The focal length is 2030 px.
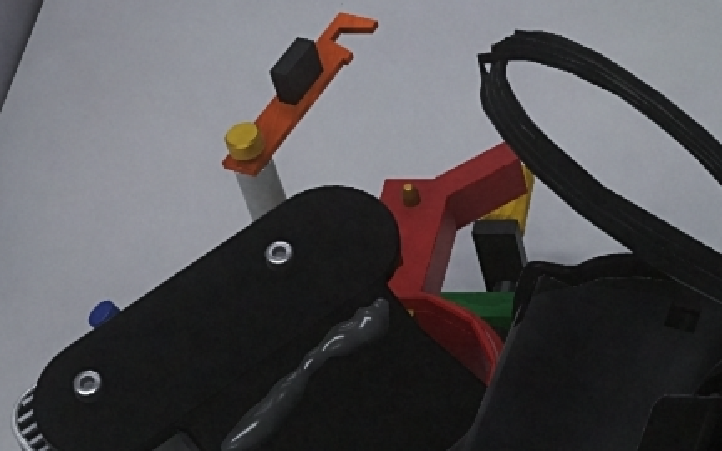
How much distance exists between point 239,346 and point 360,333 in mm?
23

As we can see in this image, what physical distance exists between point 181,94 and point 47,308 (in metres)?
0.131

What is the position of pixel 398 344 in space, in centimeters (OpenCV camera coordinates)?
(0.7, 2.2, 38.1)

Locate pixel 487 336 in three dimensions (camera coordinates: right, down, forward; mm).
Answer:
(36, 32, 580)

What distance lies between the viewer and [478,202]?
0.641 m

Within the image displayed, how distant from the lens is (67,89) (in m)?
0.947

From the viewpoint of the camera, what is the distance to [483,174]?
636mm

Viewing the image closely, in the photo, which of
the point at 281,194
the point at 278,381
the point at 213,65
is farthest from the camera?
the point at 213,65

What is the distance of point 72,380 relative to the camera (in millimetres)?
379

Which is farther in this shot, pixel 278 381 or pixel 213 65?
pixel 213 65

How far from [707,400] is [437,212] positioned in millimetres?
392

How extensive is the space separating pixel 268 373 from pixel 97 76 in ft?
1.936

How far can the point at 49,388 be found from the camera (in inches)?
14.91

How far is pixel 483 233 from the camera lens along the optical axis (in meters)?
0.722

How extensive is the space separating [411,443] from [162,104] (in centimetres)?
56.9

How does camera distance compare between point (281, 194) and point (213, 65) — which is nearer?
point (281, 194)

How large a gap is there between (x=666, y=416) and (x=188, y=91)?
2.299 feet

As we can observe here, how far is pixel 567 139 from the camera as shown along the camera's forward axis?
849 millimetres

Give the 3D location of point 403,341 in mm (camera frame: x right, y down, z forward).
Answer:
(8, 22, 382)

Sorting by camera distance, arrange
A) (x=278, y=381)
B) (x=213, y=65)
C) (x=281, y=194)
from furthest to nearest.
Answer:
(x=213, y=65), (x=281, y=194), (x=278, y=381)

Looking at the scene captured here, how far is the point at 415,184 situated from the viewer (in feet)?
2.097

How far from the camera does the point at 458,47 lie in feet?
2.972
